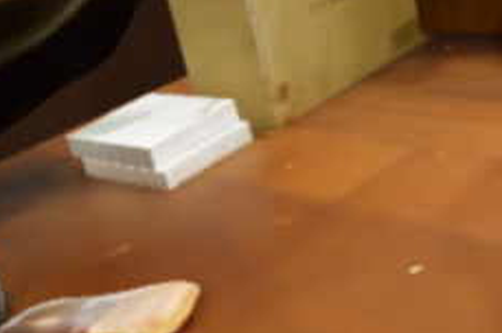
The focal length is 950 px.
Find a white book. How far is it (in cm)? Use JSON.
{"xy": [176, 125], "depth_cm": 96.2}
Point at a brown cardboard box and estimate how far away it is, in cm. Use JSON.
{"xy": [244, 9], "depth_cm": 95.8}
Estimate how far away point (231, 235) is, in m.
0.81
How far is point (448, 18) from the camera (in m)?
1.16
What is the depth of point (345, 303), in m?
0.66
